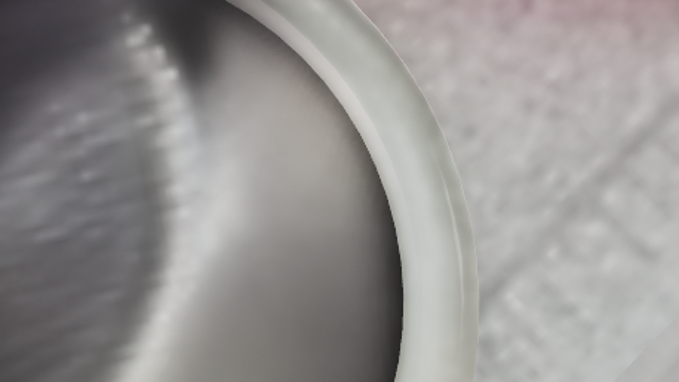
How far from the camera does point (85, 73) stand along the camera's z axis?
13.2cm

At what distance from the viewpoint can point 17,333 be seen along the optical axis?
5.15 inches

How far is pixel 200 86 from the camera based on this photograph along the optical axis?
13.3 centimetres

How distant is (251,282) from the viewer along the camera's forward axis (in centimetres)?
13.3

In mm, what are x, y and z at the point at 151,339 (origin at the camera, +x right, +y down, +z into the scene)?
(-15, 12, 132)

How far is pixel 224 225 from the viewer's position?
5.23 inches

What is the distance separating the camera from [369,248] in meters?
0.134

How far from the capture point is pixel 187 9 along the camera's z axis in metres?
0.133

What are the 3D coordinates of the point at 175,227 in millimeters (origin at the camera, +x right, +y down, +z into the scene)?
(-13, 3, 132)

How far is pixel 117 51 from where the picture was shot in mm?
133

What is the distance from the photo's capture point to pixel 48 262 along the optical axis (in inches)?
5.17

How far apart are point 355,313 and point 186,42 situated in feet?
0.083

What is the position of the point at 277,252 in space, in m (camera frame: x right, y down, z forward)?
(-0.005, 0.005, 0.133)

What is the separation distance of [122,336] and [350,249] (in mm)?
19
